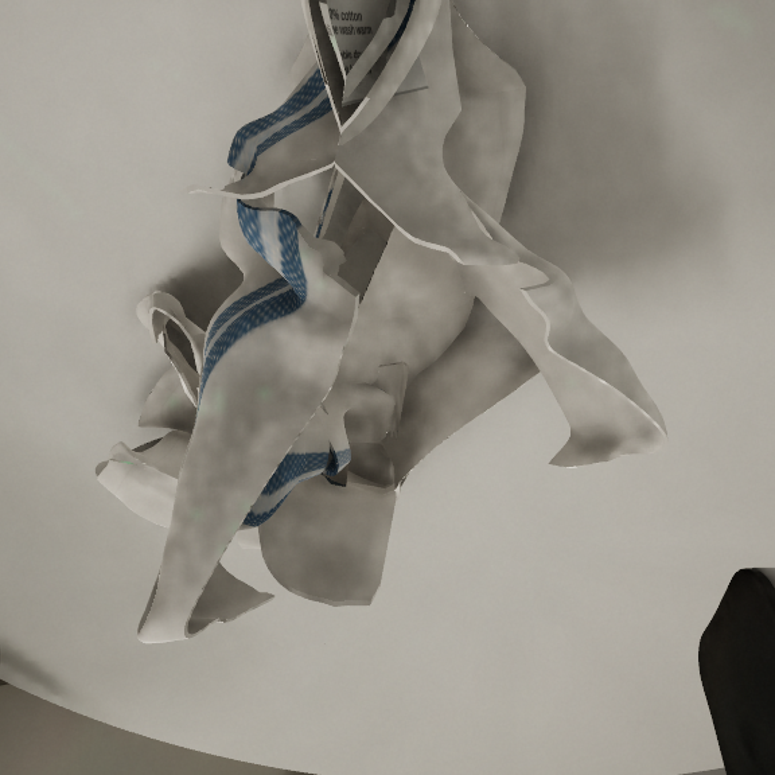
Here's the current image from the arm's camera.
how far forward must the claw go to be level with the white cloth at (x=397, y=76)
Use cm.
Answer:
roughly 11.1 cm
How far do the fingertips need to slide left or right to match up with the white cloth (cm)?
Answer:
right 0.3 cm
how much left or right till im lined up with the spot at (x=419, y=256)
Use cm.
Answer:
right 0.8 cm
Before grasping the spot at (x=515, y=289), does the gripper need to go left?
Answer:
nope
